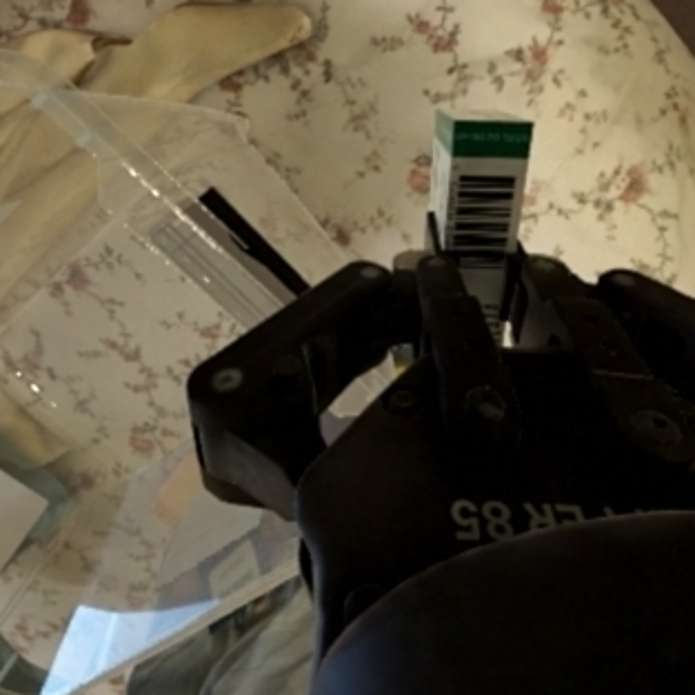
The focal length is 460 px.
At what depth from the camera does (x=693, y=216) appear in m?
0.457

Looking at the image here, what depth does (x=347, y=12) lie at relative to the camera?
0.377 metres

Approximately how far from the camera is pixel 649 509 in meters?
0.071

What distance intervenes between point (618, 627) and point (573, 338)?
0.062 metres

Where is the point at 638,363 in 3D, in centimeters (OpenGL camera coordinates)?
(5.4, -0.1, -8.4)

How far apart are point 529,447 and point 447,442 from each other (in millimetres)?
14

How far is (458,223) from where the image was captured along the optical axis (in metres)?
0.126

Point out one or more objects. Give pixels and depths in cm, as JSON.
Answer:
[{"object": "small white box", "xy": [487, 138], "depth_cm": 11.2}]

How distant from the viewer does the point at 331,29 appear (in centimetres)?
38.8

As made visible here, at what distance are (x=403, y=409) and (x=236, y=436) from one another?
0.029 metres

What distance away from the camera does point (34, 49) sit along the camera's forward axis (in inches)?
15.47

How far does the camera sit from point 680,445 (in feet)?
0.232

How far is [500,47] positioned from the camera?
38.1 centimetres

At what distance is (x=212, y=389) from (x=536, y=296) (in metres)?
0.076

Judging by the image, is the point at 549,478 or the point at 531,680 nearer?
the point at 531,680

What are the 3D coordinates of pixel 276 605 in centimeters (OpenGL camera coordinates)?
(-7.5, -27.3, -63.7)
